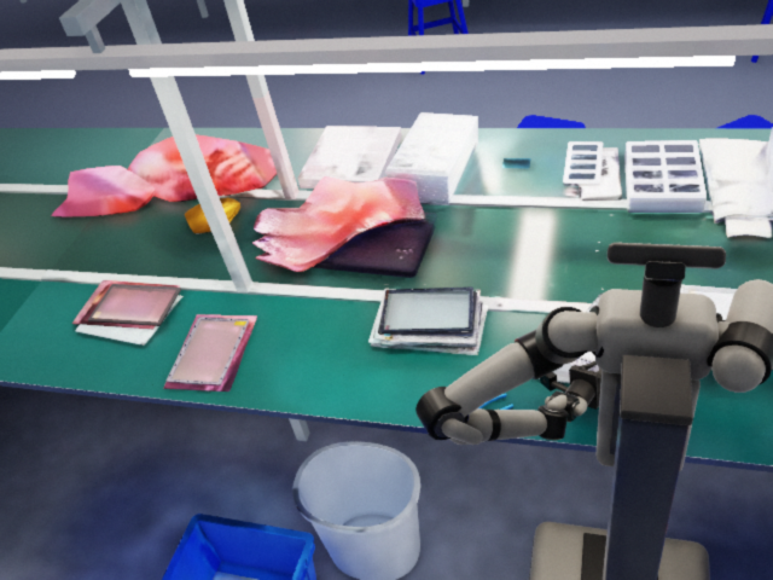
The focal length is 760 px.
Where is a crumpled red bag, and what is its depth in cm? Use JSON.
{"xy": [341, 212], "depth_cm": 241.2}
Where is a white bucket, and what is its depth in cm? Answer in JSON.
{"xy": [366, 487], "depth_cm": 244.1}
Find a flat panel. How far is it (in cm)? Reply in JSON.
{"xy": [116, 300], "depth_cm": 233.1}
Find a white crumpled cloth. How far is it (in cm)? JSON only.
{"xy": [737, 163], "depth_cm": 235.5}
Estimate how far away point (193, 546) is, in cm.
234.0
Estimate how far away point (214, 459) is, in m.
2.80
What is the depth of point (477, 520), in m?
2.47
